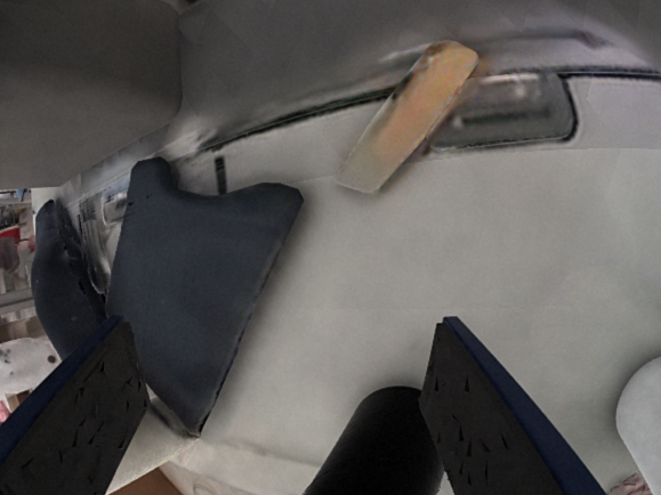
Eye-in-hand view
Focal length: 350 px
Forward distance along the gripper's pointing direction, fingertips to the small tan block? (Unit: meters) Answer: 0.080
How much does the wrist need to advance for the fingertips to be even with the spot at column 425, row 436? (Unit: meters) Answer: 0.027
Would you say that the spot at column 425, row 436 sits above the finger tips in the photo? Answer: no
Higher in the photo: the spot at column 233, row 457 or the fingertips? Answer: the fingertips
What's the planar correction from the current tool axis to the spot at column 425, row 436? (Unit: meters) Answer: 0.055 right and 0.055 down
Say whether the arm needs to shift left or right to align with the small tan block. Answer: right
